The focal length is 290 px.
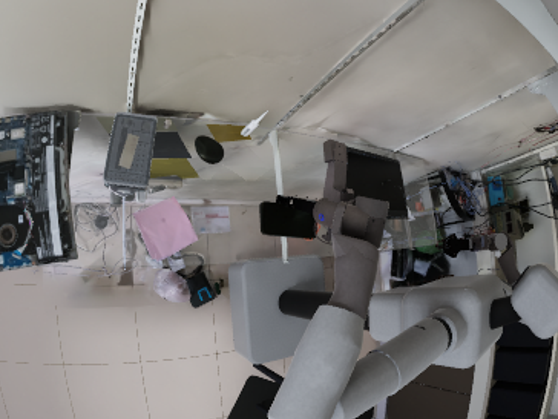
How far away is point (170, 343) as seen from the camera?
1.279 meters

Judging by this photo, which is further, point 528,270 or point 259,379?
point 259,379

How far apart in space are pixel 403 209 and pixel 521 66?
620mm

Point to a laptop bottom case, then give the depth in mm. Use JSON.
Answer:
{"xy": [39, 146], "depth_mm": 434}

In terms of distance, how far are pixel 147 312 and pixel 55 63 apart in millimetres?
1214

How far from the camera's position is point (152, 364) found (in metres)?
1.206

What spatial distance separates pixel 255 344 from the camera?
1244 millimetres

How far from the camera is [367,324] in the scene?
85.5 centimetres

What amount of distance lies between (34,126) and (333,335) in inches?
26.77

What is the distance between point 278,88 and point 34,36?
0.498m

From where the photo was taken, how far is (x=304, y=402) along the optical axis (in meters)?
0.313

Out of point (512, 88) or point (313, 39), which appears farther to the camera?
point (512, 88)

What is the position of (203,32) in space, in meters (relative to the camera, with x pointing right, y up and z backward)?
(-0.117, 0.293, -0.404)

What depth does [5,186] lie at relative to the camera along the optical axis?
1.265ft

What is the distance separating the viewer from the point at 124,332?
3.864 feet

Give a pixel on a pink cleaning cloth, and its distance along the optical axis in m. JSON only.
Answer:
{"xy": [163, 235], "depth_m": 0.562}

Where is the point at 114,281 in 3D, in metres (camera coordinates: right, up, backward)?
(-0.791, -0.352, -1.207)

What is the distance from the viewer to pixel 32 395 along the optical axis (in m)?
0.838
